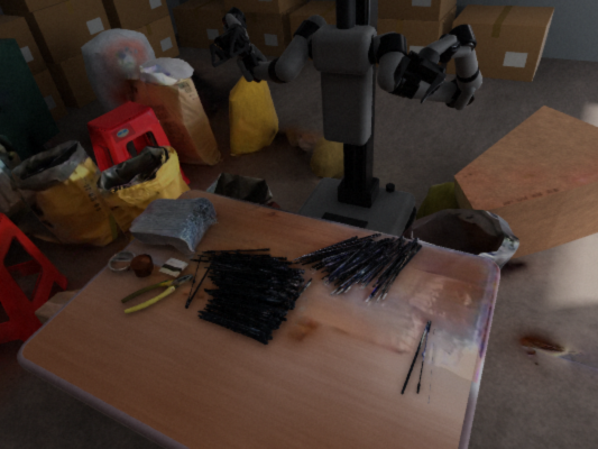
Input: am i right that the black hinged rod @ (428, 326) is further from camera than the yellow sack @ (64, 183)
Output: no
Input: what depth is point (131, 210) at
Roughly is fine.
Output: 6 feet, roughly.
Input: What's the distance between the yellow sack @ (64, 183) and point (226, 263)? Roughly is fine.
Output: It comes to 4 feet.
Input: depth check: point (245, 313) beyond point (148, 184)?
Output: no
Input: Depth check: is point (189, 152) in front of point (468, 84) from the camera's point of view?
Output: no
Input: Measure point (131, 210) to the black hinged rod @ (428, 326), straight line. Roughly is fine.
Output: My estimate is 5 feet.
